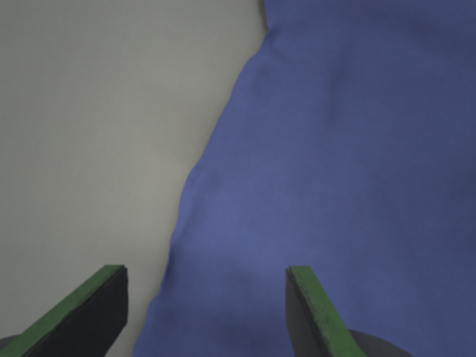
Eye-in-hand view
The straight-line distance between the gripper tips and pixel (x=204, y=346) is 110 mm.
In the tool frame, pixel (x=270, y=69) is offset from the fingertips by 38 mm right, 122 mm up and 104 mm forward.
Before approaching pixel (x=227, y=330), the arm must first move 4 mm right and 76 mm down.
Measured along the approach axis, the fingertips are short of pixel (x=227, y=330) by 65 mm.
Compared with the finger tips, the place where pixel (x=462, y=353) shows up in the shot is lower.
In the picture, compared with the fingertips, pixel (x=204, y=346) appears lower.
